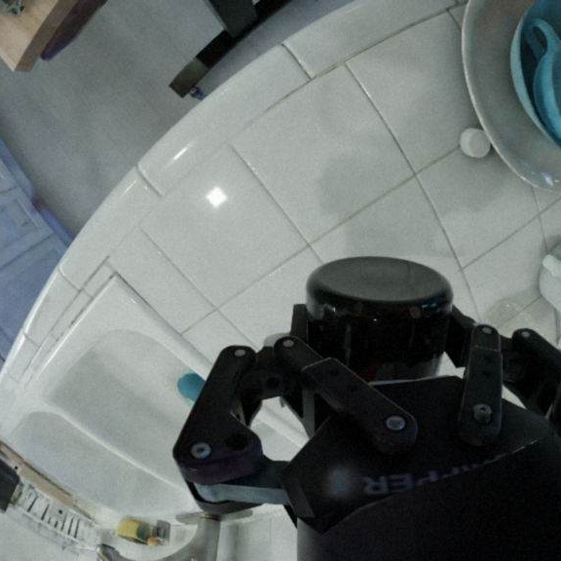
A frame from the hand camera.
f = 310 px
Estimate the left/right move needed to align the gripper with the white bottle cap. -> right 4.4 inches
Tell me the up/down offset of the white bottle cap relative to the end effector's line of sight in the wrist image. -> up 4.3 inches
How far does the arm still need to advance before the fingertips are even with the white bottle cap? -> 3.5 inches
